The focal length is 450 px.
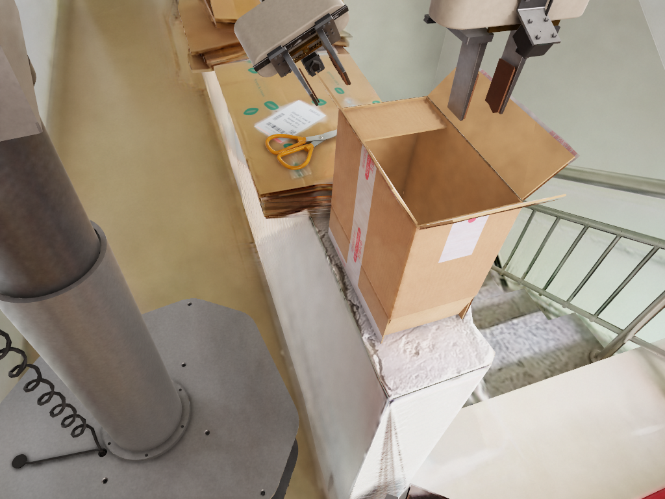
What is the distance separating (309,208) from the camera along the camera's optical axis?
32.58 inches

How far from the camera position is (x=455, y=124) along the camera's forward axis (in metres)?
0.617

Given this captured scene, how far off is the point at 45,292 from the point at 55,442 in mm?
613

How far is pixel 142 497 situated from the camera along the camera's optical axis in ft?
3.043

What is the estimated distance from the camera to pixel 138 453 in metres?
0.972

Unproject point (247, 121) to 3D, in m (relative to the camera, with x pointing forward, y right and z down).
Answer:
(0.917, -0.173, -0.262)

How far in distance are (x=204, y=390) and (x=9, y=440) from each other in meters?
0.419

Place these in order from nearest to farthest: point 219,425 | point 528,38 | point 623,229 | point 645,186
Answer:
point 528,38
point 219,425
point 645,186
point 623,229

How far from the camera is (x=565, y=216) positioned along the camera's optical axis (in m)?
1.826

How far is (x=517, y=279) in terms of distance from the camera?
2222mm

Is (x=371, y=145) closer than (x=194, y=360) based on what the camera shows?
Yes

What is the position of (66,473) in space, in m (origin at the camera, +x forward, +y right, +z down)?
(0.948, -0.561, 0.472)

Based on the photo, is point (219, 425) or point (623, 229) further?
point (623, 229)

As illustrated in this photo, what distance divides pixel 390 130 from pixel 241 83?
21.04 inches

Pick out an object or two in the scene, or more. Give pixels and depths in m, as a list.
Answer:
- metal stair railing (655,242): 1.485 m
- yellow handled scissors (327,134): 0.889 m
- brown taped cardboard box (448,199): 0.672 m

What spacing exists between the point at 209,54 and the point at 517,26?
2.999 feet

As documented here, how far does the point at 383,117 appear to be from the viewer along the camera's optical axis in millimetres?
634

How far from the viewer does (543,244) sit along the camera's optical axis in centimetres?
198.4
